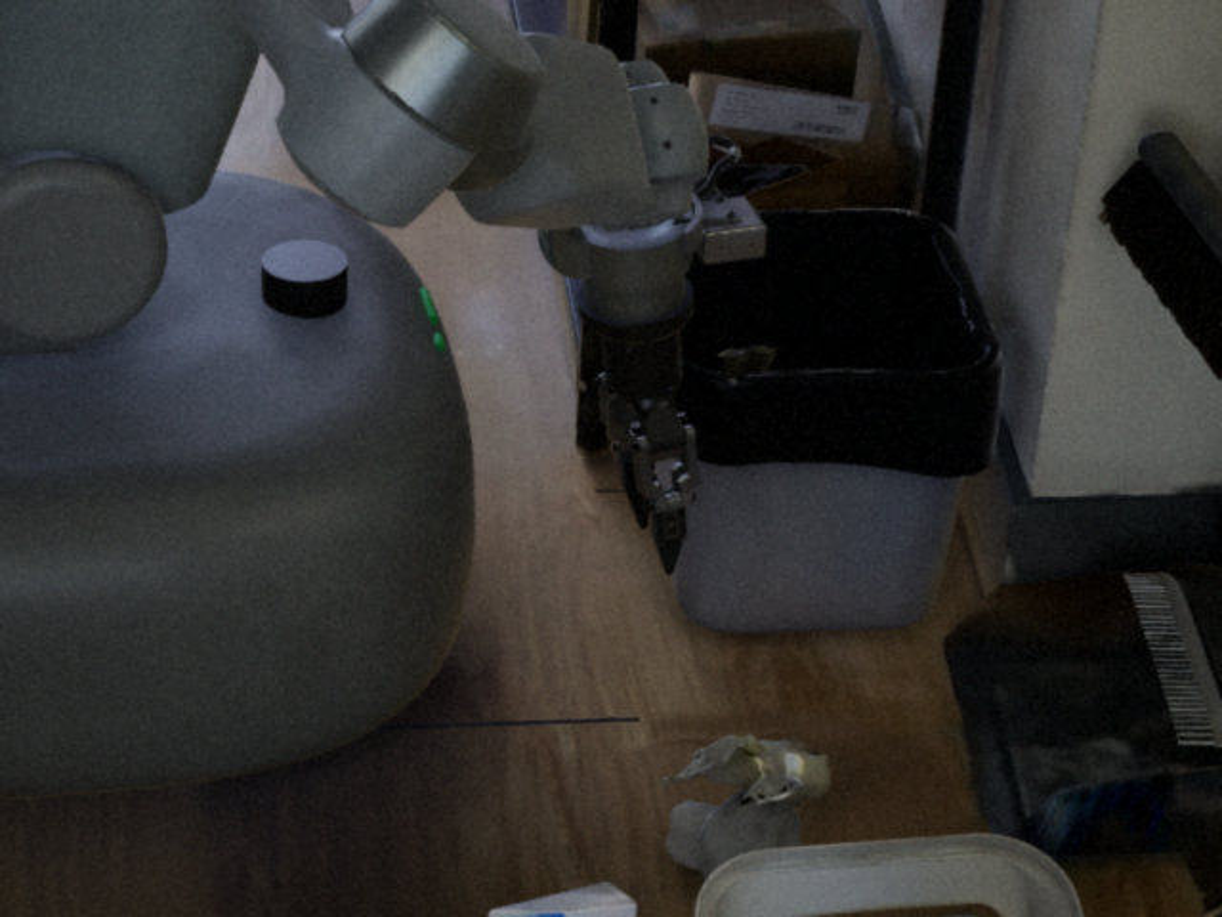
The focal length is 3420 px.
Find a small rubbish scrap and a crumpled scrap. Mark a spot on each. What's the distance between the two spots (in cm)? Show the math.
Small rubbish scrap: at (749, 356), depth ≈ 257.9 cm
Crumpled scrap: at (760, 810), depth ≈ 224.8 cm
Gap in the image plane ≈ 30.9 cm
Depth gap = 257.9 − 224.8 = 33.1 cm
Distance = √(gap in the image plane² + depth gap²) = √(30.9² + 33.1²) = 45.3 cm
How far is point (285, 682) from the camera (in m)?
2.24
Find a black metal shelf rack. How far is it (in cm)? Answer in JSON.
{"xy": [946, 174], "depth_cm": 263.4}
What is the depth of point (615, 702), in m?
2.46
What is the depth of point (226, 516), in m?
2.19
